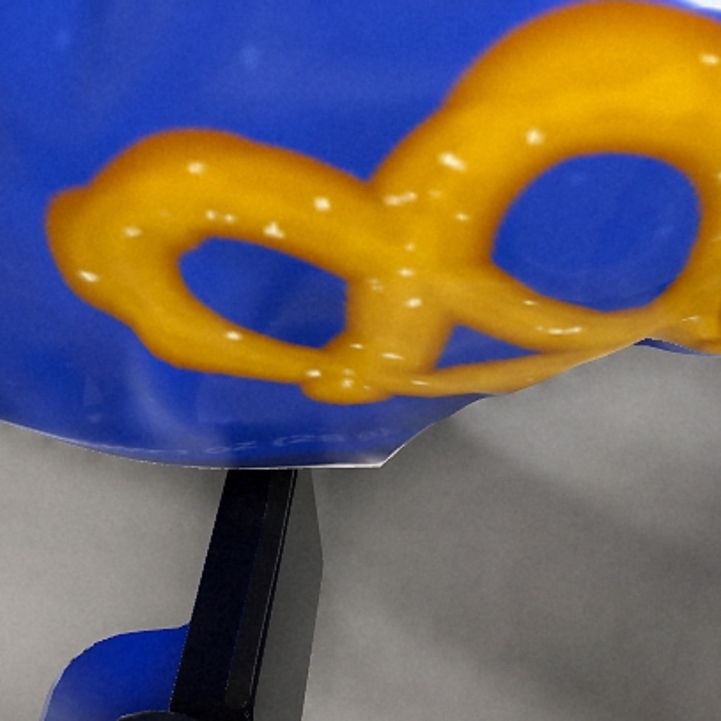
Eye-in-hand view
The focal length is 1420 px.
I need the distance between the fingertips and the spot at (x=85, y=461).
5.4 centimetres
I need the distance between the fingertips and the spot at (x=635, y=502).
1.6 centimetres
